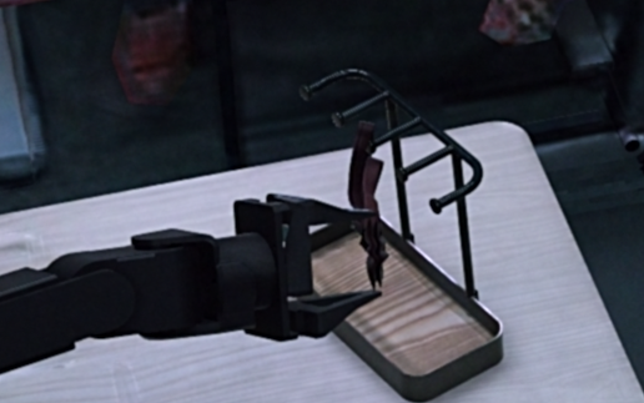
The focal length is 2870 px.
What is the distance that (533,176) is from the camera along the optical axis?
98.77 inches

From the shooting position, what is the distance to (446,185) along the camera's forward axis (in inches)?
98.71

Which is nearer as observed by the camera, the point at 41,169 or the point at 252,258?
the point at 252,258

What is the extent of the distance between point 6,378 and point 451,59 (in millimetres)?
1466

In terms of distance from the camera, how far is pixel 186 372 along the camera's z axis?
2348 millimetres

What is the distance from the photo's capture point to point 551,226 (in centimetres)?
245.7

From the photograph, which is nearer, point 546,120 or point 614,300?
point 614,300

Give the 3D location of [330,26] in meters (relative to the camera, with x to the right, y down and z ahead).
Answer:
(0.011, -0.231, 3.788)

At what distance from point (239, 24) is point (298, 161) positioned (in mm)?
1279

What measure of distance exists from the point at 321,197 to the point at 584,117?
44.56 inches

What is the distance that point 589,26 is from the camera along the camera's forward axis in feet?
12.159

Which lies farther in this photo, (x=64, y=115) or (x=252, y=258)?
(x=64, y=115)

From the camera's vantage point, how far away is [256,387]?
2.329 metres

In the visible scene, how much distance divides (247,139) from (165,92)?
329 mm

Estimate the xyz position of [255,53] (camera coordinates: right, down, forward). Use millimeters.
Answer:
(-87, -195, 3755)

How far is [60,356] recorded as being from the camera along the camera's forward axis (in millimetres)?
2372

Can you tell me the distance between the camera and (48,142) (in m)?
3.640
